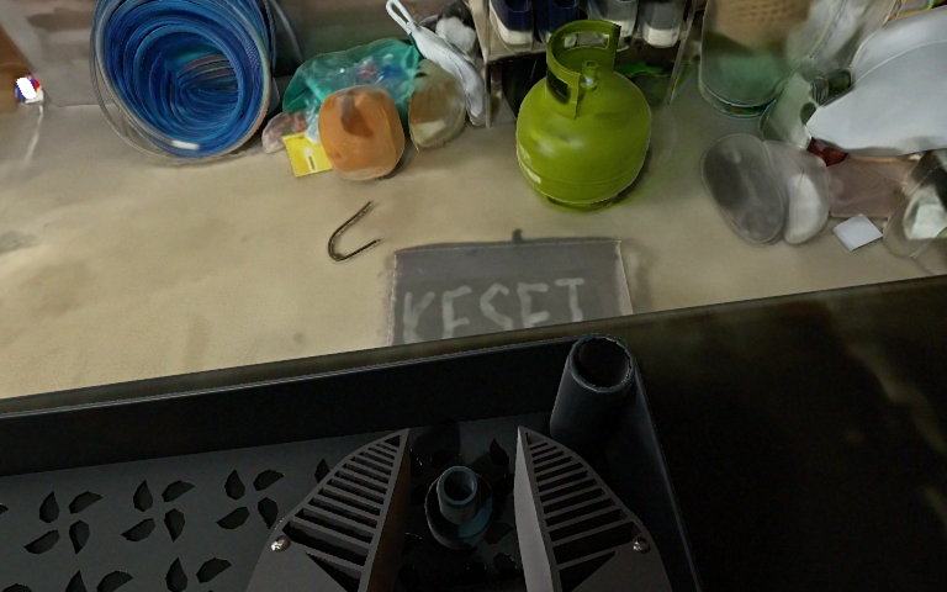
What would it take, sideways and vertically, for the arm to point at the spot at (x=149, y=476)?
=> Move 0.101 m left and 0.020 m down to align with the spot at (x=149, y=476).
Determine the lateral and vertical displacement of the end effector required to align it with the spot at (x=205, y=503) in the gripper's frame.
=> Slide 0.081 m left and 0.024 m down.
How far are you from the spot at (x=844, y=454)? Measure from the fingertips.
=> 0.130 m.
how much further does the gripper need to advance to be level with the spot at (x=149, y=476)
=> Around 0.018 m to go.
